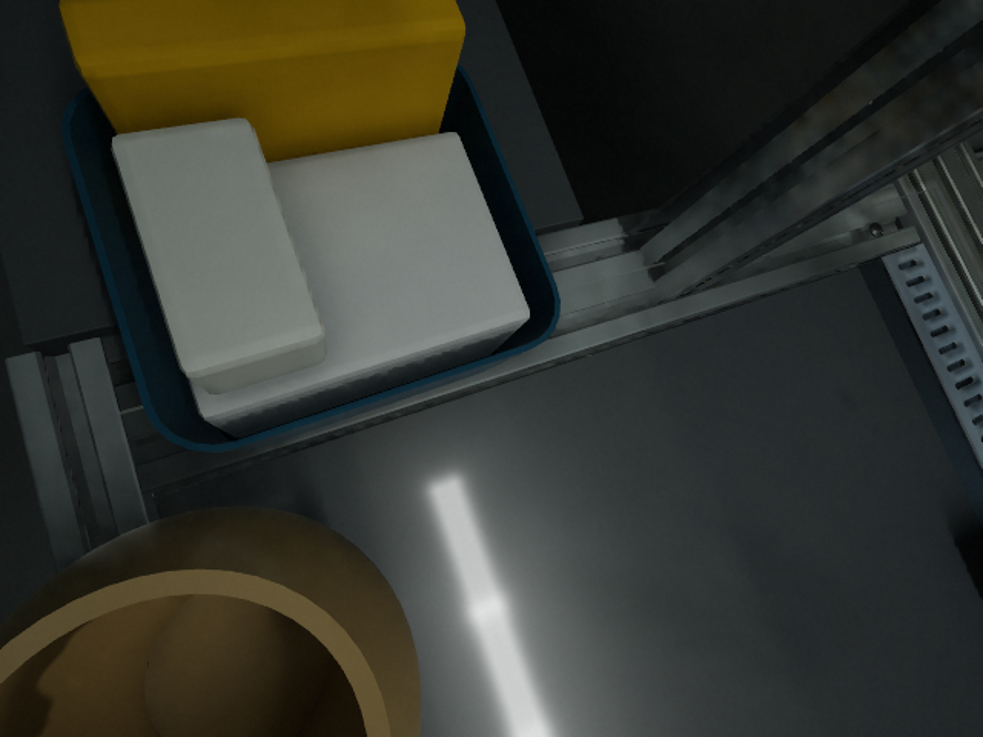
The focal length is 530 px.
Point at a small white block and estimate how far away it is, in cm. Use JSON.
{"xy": [189, 188], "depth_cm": 12.7}
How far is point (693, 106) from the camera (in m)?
1.350
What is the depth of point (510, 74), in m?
0.265
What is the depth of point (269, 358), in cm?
12.8
